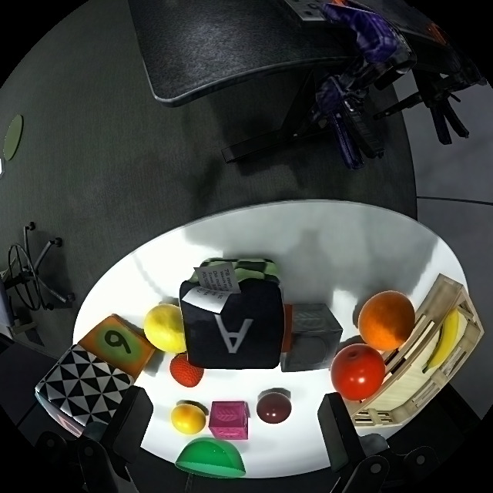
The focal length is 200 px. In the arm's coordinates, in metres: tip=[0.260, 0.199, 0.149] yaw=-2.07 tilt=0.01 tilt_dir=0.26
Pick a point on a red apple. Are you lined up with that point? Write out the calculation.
Red apple: at (367, 369)
Where the gripper would land: (237, 332)
Gap right in the picture ~ 0.144 m
Gap up in the picture ~ -0.084 m
Picture right, in the arm's axes = (cos(yaw), sin(yaw)) = (cos(-2.07), sin(-2.07)) = (-0.479, -0.878)
Picture up, in the arm's axes = (-sin(yaw), cos(yaw)) = (0.878, -0.479)
Move = gap right * picture right + gap up * picture up = 0.144 * (-0.479, -0.878) + (-0.084) * (0.878, -0.479) = (-0.143, -0.086) m
Goal = tip + move = (0.260, 0.199) + (-0.143, -0.086) = (0.117, 0.113) m
Length of the move = sqrt((-0.143)**2 + (-0.086)**2) = 0.167 m
Lined up (within 0.02 m)? 0.167 >= 0.02, so no
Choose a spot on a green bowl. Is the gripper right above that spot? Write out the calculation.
Green bowl: at (209, 460)
Where the gripper would land: (237, 332)
Gap right in the picture ~ -0.065 m
Gap up in the picture ~ -0.350 m
Picture right, in the arm's axes = (cos(yaw), sin(yaw)) = (cos(-2.07), sin(-2.07)) = (-0.479, -0.878)
Picture up, in the arm's axes = (-sin(yaw), cos(yaw)) = (0.878, -0.479)
Move = gap right * picture right + gap up * picture up = -0.065 * (-0.479, -0.878) + (-0.350) * (0.878, -0.479) = (-0.276, 0.225) m
Goal = tip + move = (0.260, 0.199) + (-0.276, 0.225) = (-0.016, 0.424) m
Length of the move = sqrt((-0.276)**2 + 0.225**2) = 0.356 m
Lined up (within 0.02 m)? 0.356 >= 0.02, so no
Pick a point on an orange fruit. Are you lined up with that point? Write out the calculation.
Orange fruit: at (387, 327)
Where the gripper would land: (237, 332)
Gap right in the picture ~ 0.149 m
Gap up in the picture ~ -0.026 m, ignoring height (the point only appears above the landing spot because of the viewpoint)
Picture right, in the arm's axes = (cos(yaw), sin(yaw)) = (cos(-2.07), sin(-2.07)) = (-0.479, -0.878)
Picture up, in the arm's axes = (-sin(yaw), cos(yaw)) = (0.878, -0.479)
Move = gap right * picture right + gap up * picture up = 0.149 * (-0.479, -0.878) + (-0.026) * (0.878, -0.479) = (-0.094, -0.118) m
Goal = tip + move = (0.260, 0.199) + (-0.094, -0.118) = (0.166, 0.081) m
Length of the move = sqrt((-0.094)**2 + (-0.118)**2) = 0.151 m
Lined up (within 0.02 m)? 0.151 >= 0.02, so no
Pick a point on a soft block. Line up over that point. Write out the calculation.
Soft block: at (229, 337)
Where the gripper would land: (237, 332)
Gap right in the picture ~ -0.006 m
Gap up in the picture ~ -0.004 m
Picture right, in the arm's axes = (cos(yaw), sin(yaw)) = (cos(-2.07), sin(-2.07)) = (-0.479, -0.878)
Picture up, in the arm's axes = (-sin(yaw), cos(yaw)) = (0.878, -0.479)
Move = gap right * picture right + gap up * picture up = -0.006 * (-0.479, -0.878) + (-0.004) * (0.878, -0.479) = (-0.001, 0.007) m
Goal = tip + move = (0.260, 0.199) + (-0.001, 0.007) = (0.259, 0.206) m
Length of the move = sqrt((-0.001)**2 + 0.007**2) = 0.007 m
Already lined up (within 0.02 m)? 0.007 < 0.02, so yes
